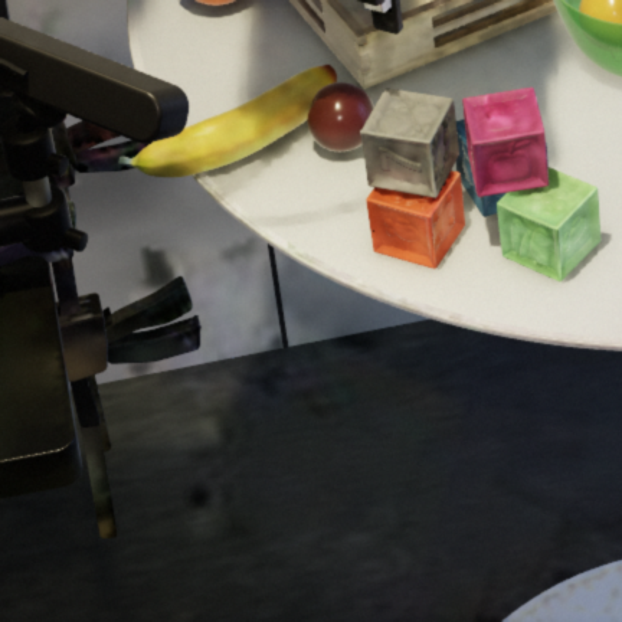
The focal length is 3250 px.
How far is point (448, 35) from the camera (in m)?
2.599
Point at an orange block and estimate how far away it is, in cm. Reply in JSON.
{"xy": [392, 228], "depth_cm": 240.3}
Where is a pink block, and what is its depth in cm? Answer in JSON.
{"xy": [510, 144], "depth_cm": 235.7}
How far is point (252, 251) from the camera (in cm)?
377.6
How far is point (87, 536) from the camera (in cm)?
368.6
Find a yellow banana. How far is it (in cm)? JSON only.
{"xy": [300, 91], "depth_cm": 251.3}
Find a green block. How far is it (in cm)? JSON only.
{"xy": [568, 213], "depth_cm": 236.8}
